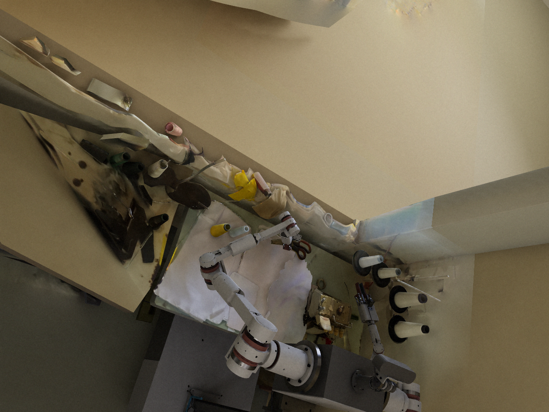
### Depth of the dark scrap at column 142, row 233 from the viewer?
Roughly 1.83 metres.

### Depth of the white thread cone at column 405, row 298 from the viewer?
Roughly 2.17 metres.

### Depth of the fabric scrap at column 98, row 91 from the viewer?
Roughly 1.71 metres.

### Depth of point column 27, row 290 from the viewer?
Roughly 2.22 metres.

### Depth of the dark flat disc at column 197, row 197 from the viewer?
Roughly 1.97 metres.

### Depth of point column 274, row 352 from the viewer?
Roughly 1.40 metres.

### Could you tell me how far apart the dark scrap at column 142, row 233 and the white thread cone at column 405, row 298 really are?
Roughly 1.23 metres.

